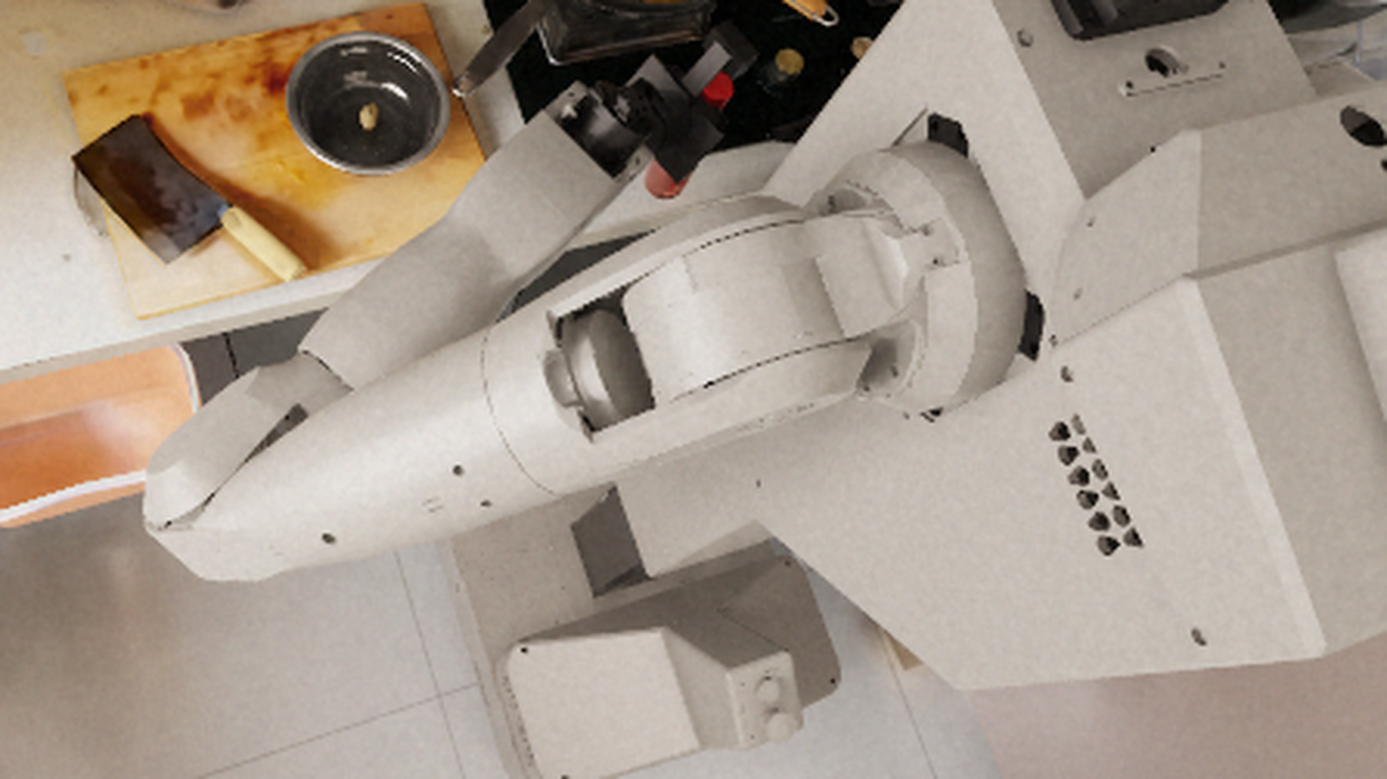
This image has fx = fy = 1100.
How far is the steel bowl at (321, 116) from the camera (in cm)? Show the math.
Actual span ≈ 17.7 cm
Opposite edges: (285, 103), (449, 103)
Span in the image = 449 - 285 = 164 px
Depth = focal length * actual span / span in the image = 1100 * 17.7 / 164 = 118.7 cm
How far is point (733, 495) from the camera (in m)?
1.012
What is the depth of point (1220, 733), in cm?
145.0
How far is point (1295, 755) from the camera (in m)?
1.346
